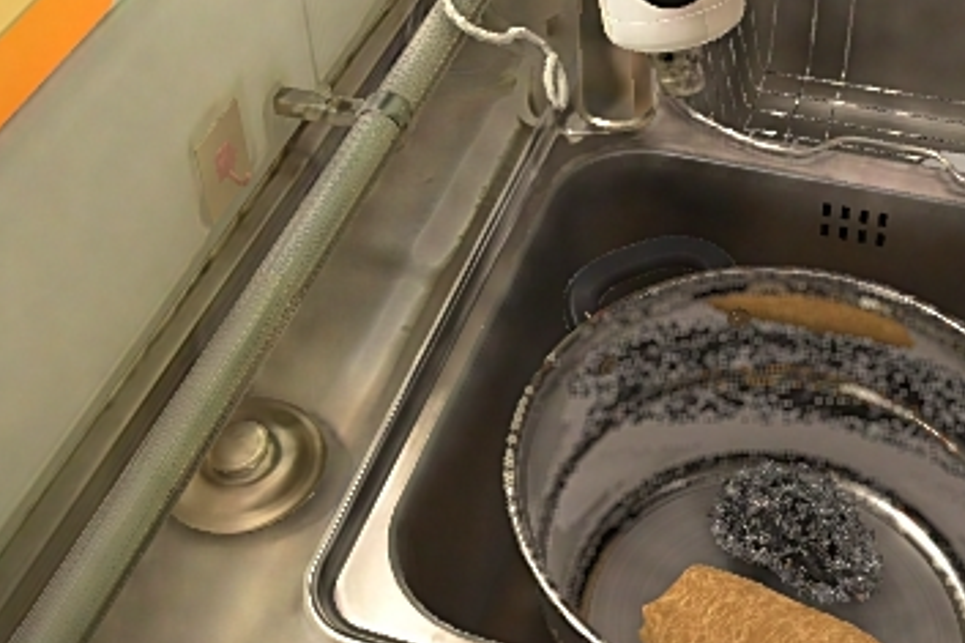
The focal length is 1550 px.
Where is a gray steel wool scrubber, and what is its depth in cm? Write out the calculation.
Position in the image: (766, 513)
Opposite edges: (724, 482), (879, 569)
Size in pixels = √((879 − 724)² + (569 − 482)²) = 178 px
Real size ≈ 10.3 cm
Distance = focal length × real size ÷ size in pixels = 1550 × 10.3 ÷ 178 = 89.7 cm
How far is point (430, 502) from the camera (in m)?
0.794
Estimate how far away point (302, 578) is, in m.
0.723
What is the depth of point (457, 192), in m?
0.930
